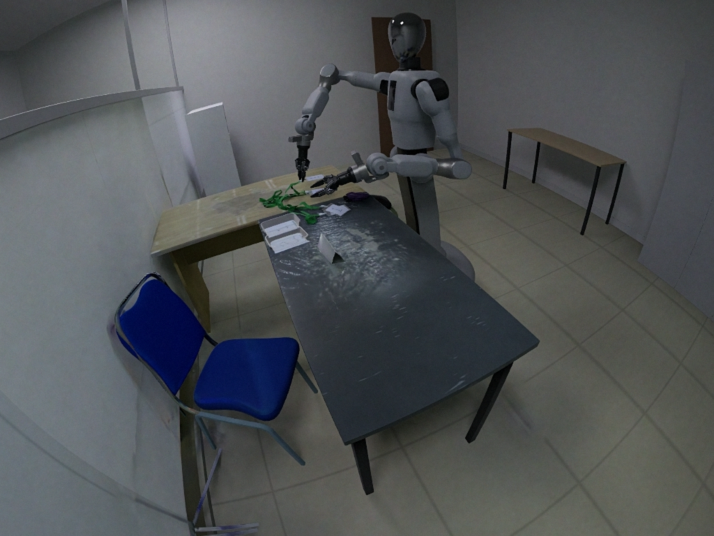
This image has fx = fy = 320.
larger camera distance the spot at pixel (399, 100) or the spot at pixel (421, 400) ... spot at pixel (399, 100)
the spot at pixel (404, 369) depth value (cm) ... 78.2
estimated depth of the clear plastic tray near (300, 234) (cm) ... 137.8
